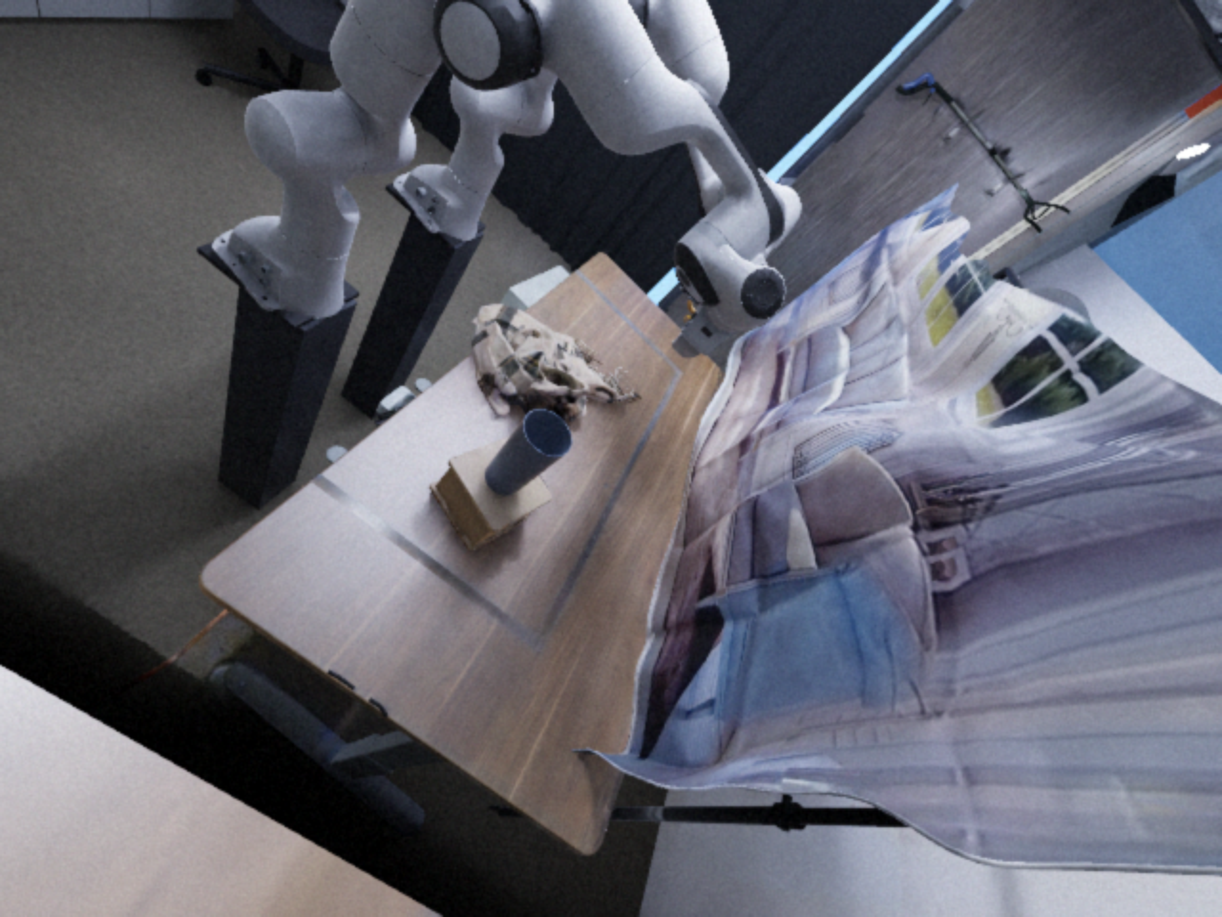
Question: Across, is the blue grey cup near (552, 440) bigger than 3.2 centimeters? Write 1 for yes and 0 for no.
Answer: 1

Question: What size is the blue grey cup near (552, 440) along its longest edge? Tell me briefly.
Answer: The length of the blue grey cup near (552, 440) is about 18.0 centimeters.

